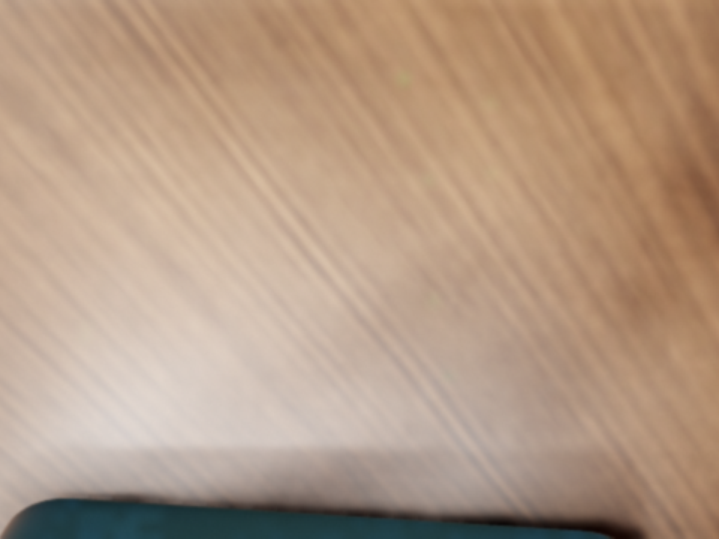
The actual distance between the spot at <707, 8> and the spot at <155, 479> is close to 0.074 metres.
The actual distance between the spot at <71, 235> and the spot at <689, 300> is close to 0.061 metres.
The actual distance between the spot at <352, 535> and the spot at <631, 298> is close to 0.039 metres.
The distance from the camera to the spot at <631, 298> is 0.073 metres.
